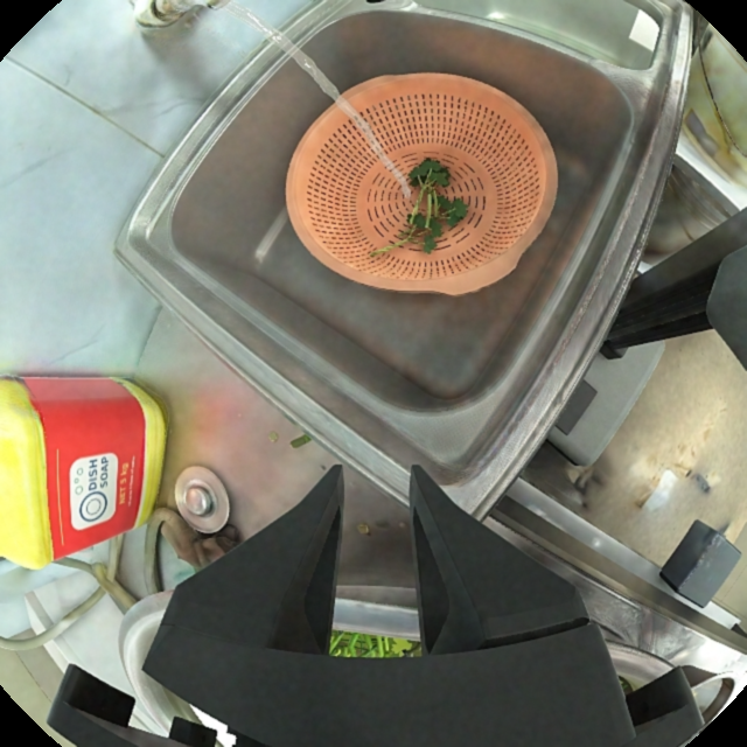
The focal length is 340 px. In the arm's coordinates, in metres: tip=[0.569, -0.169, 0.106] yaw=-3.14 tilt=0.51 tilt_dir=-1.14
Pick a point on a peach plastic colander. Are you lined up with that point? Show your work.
Peach plastic colander: pixel (350, 255)
Where the gripper would land: (411, 434)
Gap right in the picture ~ -0.085 m
Gap up in the picture ~ 0.177 m
Picture right, in the arm's axes = (cos(yaw), sin(yaw)) = (cos(-3.14), sin(-3.14)) = (-1.000, -0.002)
Picture up, in the arm's axes = (-sin(yaw), cos(yaw)) = (0.002, -1.000)
Move = gap right * picture right + gap up * picture up = -0.085 * (-1.000, -0.002) + 0.177 * (0.002, -1.000) = (0.085, -0.177) m
Goal = tip + move = (0.569, -0.169) + (0.085, -0.177) = (0.654, -0.346) m
Distance to move = sqrt(0.085**2 + (-0.177)**2) = 0.196 m
Lined up (within 0.02 m)? 0.196 >= 0.02, so no
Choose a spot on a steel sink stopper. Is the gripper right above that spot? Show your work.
Steel sink stopper: pixel (213, 507)
Where the gripper would land: (411, 434)
Gap right in the picture ~ -0.250 m
Gap up in the picture ~ -0.124 m
Picture right, in the arm's axes = (cos(yaw), sin(yaw)) = (cos(-3.14), sin(-3.14)) = (-1.000, -0.002)
Picture up, in the arm's axes = (-sin(yaw), cos(yaw)) = (0.002, -1.000)
Move = gap right * picture right + gap up * picture up = -0.250 * (-1.000, -0.002) + (-0.124) * (0.002, -1.000) = (0.250, 0.124) m
Goal = tip + move = (0.569, -0.169) + (0.250, 0.124) = (0.819, -0.045) m
Distance to move = sqrt(0.250**2 + 0.124**2) = 0.279 m
Lined up (within 0.02 m)? 0.279 >= 0.02, so no
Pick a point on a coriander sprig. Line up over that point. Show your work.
Coriander sprig: pixel (456, 215)
Where the gripper would land: (411, 434)
Gap right in the picture ~ 0.038 m
Gap up in the picture ~ 0.229 m
Picture right, in the arm's axes = (cos(yaw), sin(yaw)) = (cos(-3.14), sin(-3.14)) = (-1.000, -0.002)
Picture up, in the arm's axes = (-sin(yaw), cos(yaw)) = (0.002, -1.000)
Move = gap right * picture right + gap up * picture up = 0.038 * (-1.000, -0.002) + 0.229 * (0.002, -1.000) = (-0.038, -0.229) m
Goal = tip + move = (0.569, -0.169) + (-0.038, -0.229) = (0.531, -0.398) m
Distance to move = sqrt((-0.038)**2 + (-0.229)**2) = 0.232 m
Lined up before the move (within 0.02 m)? 0.232 >= 0.02, so no
